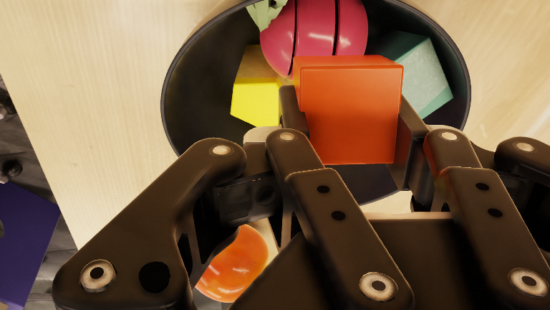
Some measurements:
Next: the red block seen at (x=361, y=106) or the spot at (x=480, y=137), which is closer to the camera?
red block seen at (x=361, y=106)
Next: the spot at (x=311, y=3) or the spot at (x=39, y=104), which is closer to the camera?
spot at (x=311, y=3)
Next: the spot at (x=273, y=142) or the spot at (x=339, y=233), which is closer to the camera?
spot at (x=339, y=233)
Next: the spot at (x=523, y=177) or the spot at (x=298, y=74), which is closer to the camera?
spot at (x=523, y=177)
